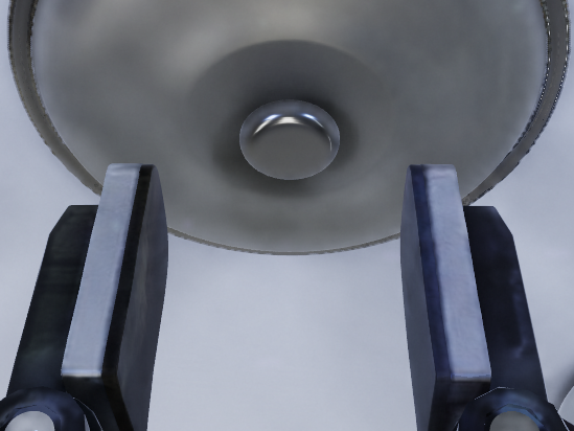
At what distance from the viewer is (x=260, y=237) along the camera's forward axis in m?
0.178

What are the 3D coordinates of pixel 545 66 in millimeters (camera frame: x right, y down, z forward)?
(44, -25, 155)

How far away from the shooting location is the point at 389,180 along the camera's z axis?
16.3 cm

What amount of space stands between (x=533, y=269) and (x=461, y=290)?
0.091m

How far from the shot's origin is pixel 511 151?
0.559 ft

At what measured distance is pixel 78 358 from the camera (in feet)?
0.357

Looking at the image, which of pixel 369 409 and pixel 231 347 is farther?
pixel 369 409

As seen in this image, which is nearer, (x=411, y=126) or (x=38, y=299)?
(x=38, y=299)

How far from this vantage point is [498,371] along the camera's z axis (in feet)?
0.362

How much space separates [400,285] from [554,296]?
0.114 feet

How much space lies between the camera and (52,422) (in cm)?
10.2

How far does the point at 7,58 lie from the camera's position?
0.157 m

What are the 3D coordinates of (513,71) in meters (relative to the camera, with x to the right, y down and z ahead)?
(0.037, -0.023, 0.148)

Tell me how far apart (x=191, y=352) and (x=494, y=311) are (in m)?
0.120

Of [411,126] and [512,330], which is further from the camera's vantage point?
[411,126]

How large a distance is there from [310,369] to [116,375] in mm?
125

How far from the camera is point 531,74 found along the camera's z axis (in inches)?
5.94

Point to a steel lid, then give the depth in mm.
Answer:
(261, 108), 144 mm
